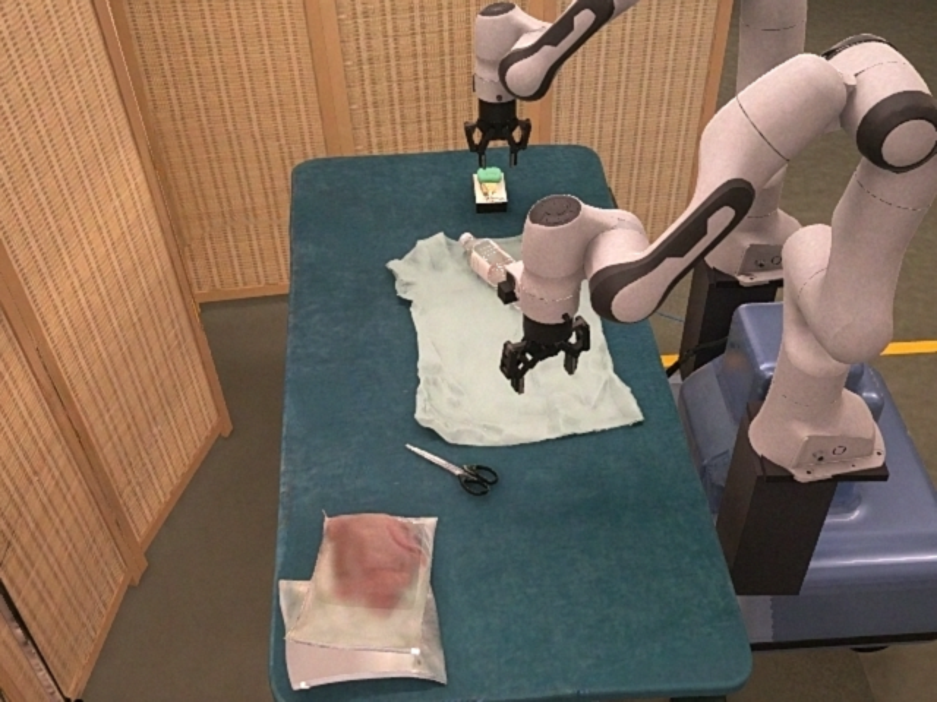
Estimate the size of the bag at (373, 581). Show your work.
Physical size ≈ 17.3 cm
Endpoints: (313, 574), (428, 588)
Size in pixels = √((428 - 313)² + (588 - 574)²) = 116 px
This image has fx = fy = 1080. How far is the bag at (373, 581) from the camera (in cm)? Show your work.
Distance = focal length × physical size / size in pixels = 1080 × 17.3 / 116 = 161.1 cm
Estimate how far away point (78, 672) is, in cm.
229.0
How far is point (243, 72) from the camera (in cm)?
274.7
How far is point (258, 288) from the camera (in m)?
3.223
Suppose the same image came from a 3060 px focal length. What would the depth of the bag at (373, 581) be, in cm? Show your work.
Distance = focal length × physical size / size in pixels = 3060 × 17.3 / 116 = 456.4 cm
